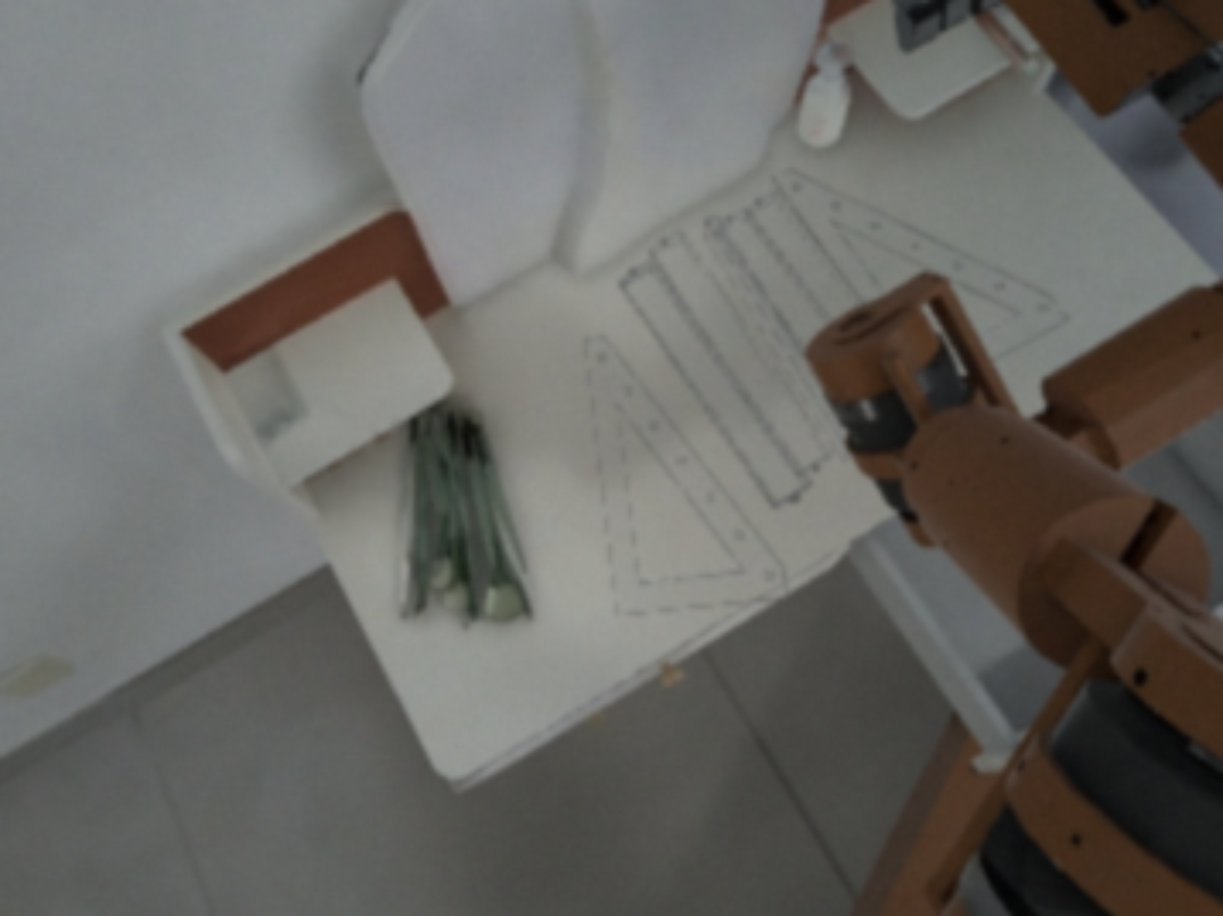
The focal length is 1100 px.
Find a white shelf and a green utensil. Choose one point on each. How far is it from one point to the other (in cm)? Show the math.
White shelf: at (391, 367), depth: about 91.8 cm
Green utensil: at (500, 589), depth: about 92.7 cm
Offset across the image: about 20.8 cm
Depth offset = 92.7 - 91.8 = 0.9 cm
Total distance = sqrt(offset across the image^2 + depth offset^2) = sqrt(20.8^2 + 0.9^2) = 20.8 cm
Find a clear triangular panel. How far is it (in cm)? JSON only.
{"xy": [736, 538], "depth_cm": 93.6}
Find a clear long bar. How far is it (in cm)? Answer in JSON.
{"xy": [804, 261], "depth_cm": 101.5}
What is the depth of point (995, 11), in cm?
96.3
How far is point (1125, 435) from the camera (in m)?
0.653
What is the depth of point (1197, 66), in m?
0.725
